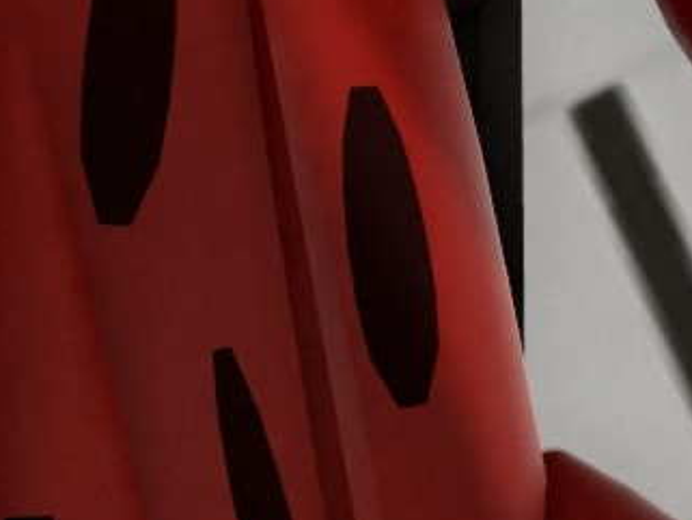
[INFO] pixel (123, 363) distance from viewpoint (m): 0.07
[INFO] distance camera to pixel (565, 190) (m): 0.15
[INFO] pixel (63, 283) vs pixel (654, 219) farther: pixel (654, 219)
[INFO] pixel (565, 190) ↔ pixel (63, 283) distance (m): 0.08
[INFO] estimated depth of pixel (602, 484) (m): 0.08
